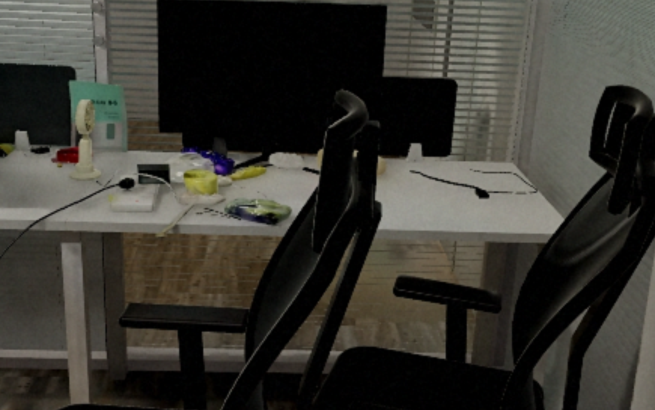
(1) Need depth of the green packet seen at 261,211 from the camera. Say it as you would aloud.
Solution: Two hundred three centimetres
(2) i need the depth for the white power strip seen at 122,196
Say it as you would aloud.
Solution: Two hundred eight centimetres
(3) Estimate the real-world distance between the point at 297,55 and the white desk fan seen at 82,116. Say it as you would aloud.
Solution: Sixty centimetres
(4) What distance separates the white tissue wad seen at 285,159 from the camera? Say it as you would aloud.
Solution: Two hundred forty-five centimetres
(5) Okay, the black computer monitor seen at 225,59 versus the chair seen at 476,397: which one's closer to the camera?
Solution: The chair
